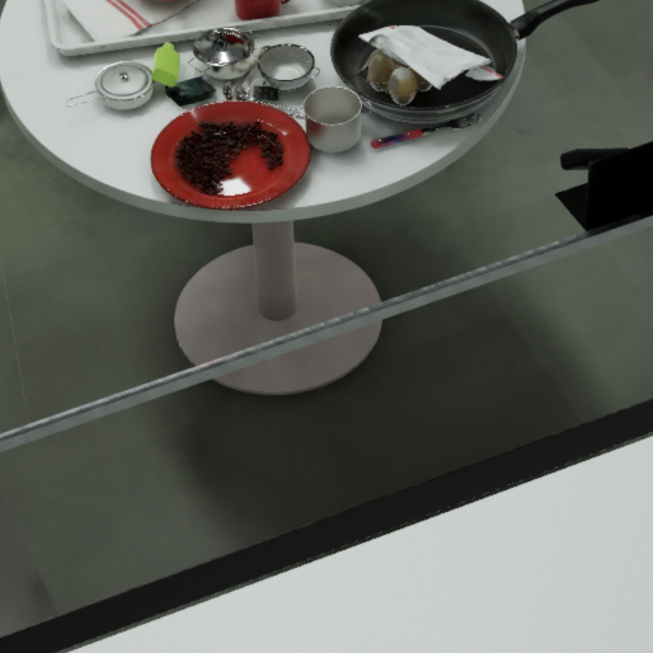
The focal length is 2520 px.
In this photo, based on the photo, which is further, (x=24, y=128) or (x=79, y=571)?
(x=79, y=571)

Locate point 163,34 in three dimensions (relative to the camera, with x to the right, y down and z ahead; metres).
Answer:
(-0.277, -0.494, 4.257)

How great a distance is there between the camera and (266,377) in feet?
15.458

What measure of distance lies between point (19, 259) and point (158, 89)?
0.870 metres

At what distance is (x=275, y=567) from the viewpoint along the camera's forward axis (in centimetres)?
439.2

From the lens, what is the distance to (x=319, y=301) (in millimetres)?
4827

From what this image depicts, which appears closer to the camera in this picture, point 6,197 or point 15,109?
point 15,109

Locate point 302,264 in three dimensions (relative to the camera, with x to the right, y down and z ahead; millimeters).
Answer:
(-46, -120, 4907)

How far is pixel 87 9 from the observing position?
4320mm

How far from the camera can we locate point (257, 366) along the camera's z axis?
4728 millimetres

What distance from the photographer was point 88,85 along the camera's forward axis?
4.221 m

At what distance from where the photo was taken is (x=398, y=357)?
4760 millimetres

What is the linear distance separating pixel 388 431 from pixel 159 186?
81.6cm

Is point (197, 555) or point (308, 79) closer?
point (308, 79)

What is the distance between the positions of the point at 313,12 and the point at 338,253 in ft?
2.547

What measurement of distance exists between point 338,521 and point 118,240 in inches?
35.91

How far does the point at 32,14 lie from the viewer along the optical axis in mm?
4356
